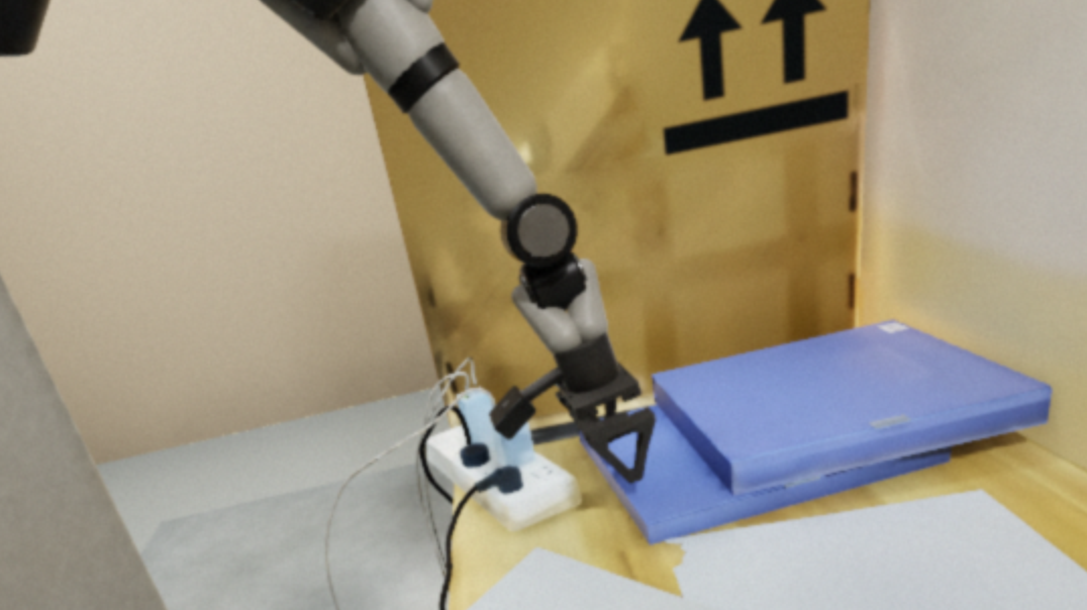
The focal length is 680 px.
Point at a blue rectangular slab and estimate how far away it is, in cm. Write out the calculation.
Location: (887, 398)
Edge pixels: (683, 437), (999, 365)
Apparent size = sqrt((999 - 683)^2 + (437 - 365)^2) = 324 px
Real size ≈ 32.7 cm
Distance = focal length * real size / apparent size = 680 * 32.7 / 324 = 68.6 cm
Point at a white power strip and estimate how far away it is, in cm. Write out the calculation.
Location: (562, 489)
Edge pixels: (496, 518), (566, 470)
Apparent size = sqrt((566 - 496)^2 + (518 - 470)^2) = 85 px
Real size ≈ 9.3 cm
Distance = focal length * real size / apparent size = 680 * 9.3 / 85 = 74.4 cm
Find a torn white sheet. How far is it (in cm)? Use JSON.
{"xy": [926, 580], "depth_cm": 53.9}
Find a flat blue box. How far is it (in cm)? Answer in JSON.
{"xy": [655, 505], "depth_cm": 66.6}
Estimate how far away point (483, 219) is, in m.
0.86
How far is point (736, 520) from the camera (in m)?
0.66
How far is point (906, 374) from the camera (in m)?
0.72
